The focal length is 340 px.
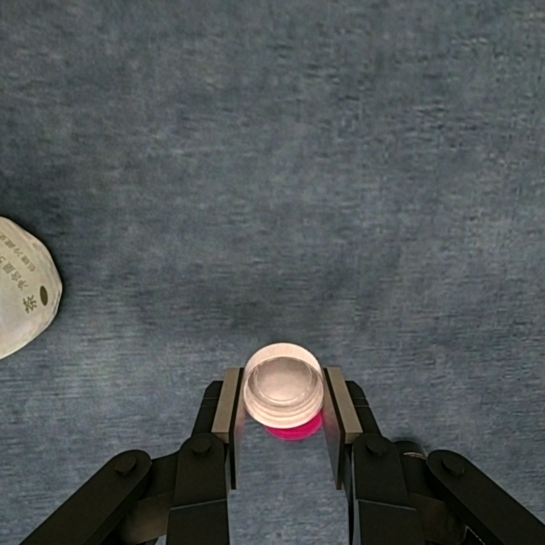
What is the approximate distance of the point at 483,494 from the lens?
8.0cm

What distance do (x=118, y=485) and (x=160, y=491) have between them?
0.010 metres

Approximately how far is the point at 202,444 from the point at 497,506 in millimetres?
72

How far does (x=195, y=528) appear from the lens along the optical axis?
67mm

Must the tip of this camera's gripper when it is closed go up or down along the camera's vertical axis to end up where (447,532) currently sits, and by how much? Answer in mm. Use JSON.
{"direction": "down", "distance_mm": 17}

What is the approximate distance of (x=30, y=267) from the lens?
0.145 m

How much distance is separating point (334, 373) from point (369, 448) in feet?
0.127

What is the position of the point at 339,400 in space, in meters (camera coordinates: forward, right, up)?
(0.113, 0.023, -0.043)

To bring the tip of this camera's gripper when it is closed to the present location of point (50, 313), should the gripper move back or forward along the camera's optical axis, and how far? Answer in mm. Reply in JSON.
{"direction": "forward", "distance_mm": 27}

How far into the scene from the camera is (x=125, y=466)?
85 millimetres

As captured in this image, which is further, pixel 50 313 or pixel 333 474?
pixel 50 313

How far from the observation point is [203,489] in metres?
0.081

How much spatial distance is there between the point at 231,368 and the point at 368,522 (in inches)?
2.90

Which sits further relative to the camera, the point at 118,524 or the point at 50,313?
the point at 50,313

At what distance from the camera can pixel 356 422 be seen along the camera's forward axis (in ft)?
0.339

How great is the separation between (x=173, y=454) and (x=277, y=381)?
2.12 inches

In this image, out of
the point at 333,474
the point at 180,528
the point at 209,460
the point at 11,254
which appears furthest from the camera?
the point at 11,254

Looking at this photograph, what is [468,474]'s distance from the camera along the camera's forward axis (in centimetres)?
8.5

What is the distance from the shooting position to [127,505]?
0.080m

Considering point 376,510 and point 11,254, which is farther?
point 11,254

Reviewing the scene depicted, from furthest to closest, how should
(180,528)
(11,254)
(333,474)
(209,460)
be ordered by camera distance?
(11,254) > (333,474) > (209,460) > (180,528)

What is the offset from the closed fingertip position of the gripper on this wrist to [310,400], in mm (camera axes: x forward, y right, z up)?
(8, 11, -5)

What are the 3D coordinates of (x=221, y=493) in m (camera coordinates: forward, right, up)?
(0.080, -0.012, -0.052)

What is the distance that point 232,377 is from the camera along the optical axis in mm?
125

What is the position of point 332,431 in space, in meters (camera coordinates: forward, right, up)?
(0.112, 0.020, -0.052)

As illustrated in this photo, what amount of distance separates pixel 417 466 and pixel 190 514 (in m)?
0.061

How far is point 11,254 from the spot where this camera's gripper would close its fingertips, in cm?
12.5
